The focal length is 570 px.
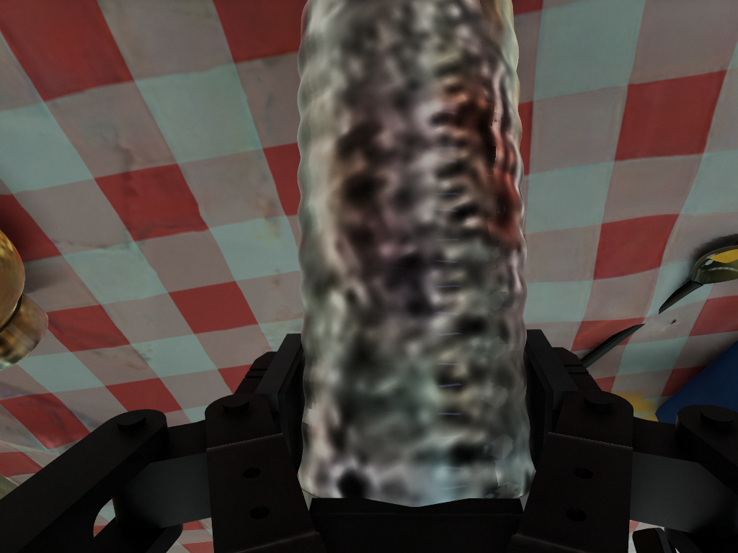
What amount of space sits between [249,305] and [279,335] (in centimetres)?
3.3

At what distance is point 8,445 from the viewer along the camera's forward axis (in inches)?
16.57

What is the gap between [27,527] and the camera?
80 mm

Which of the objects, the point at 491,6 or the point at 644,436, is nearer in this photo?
the point at 644,436

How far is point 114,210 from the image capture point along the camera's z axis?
27.2 cm

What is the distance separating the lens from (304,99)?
138 mm

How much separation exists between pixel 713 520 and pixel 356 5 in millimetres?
122

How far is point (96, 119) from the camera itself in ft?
0.775

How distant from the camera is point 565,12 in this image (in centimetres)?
21.5

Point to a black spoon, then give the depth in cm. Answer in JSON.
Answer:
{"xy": [726, 266], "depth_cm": 32.3}

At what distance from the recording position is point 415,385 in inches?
4.51

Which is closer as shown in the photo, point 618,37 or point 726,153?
point 618,37

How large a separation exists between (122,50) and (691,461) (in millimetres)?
224

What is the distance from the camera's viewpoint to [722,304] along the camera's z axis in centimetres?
35.4

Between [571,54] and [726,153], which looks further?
[726,153]

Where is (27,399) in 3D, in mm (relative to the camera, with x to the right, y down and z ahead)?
(-226, 82, 379)

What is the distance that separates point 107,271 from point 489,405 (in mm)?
246

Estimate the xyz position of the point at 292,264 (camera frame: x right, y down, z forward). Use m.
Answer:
(-0.041, -0.006, 0.307)
